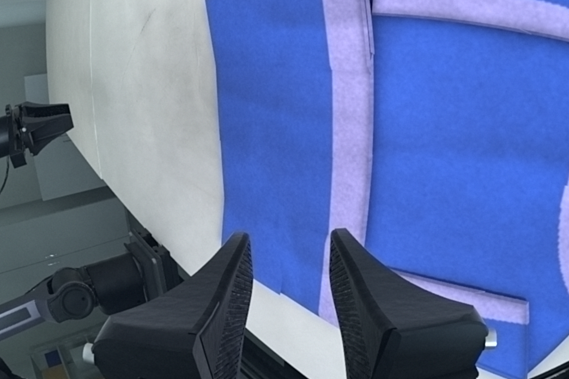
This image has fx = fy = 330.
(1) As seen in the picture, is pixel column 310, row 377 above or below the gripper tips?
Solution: Below.
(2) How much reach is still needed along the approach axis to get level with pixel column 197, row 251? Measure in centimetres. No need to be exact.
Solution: Approximately 24 centimetres.
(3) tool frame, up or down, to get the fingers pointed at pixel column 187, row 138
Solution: Down.
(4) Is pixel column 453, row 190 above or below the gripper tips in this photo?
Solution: Above.
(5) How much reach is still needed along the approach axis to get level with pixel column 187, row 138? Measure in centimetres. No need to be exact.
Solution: Approximately 25 centimetres.
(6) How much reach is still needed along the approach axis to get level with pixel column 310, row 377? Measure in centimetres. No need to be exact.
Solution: Approximately 10 centimetres.
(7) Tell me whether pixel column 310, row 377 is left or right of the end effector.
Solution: Right.
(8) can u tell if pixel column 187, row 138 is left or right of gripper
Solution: Left.
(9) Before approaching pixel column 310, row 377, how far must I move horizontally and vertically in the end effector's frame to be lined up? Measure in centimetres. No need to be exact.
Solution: 3 centimetres to the right and 24 centimetres down.
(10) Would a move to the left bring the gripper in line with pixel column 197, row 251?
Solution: Yes.
